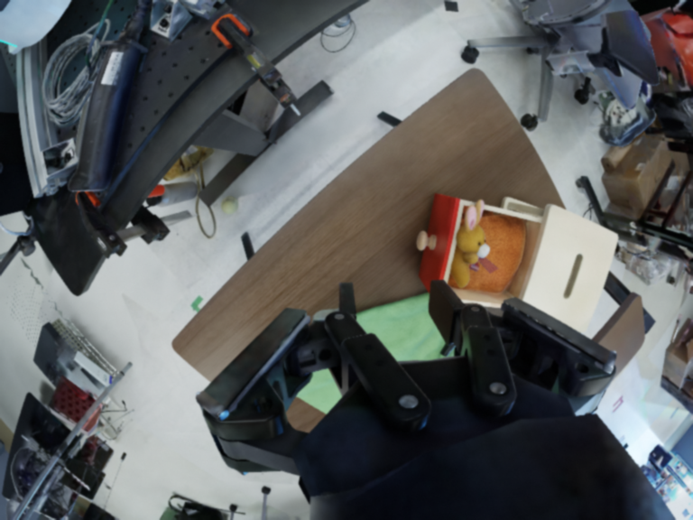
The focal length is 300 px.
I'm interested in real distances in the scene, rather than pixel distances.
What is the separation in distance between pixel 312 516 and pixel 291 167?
3.462 ft

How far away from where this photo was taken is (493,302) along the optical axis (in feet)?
1.043

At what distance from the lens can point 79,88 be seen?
0.211 meters

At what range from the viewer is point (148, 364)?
1227 millimetres

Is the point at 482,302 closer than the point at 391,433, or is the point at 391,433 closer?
the point at 391,433

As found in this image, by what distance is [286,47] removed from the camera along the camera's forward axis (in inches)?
10.22

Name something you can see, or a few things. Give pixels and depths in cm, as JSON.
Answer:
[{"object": "orange bunny doll", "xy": [475, 248], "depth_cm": 28.7}]

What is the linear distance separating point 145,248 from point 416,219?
3.791ft

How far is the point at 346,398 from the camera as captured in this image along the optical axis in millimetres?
80

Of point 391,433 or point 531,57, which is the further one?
point 531,57

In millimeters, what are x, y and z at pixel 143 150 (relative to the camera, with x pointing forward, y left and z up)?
(279, 238, 129)

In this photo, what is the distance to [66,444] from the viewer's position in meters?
0.637

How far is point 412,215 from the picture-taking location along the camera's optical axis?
0.380 meters

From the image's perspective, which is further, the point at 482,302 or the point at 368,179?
the point at 368,179

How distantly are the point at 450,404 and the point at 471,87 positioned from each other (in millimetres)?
402

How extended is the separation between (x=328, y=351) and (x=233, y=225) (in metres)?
1.044

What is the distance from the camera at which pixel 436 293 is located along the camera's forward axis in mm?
156

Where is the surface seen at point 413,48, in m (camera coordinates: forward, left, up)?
(0.898, -0.249, 0.785)
